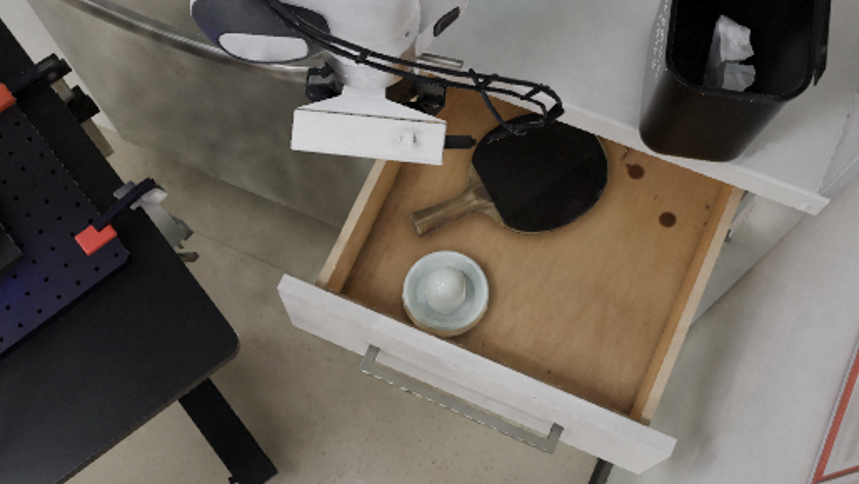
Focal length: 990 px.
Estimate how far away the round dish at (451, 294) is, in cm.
117.6
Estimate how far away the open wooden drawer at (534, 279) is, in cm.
109.0
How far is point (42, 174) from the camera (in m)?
1.11
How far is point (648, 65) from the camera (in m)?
1.02
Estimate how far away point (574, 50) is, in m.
1.08
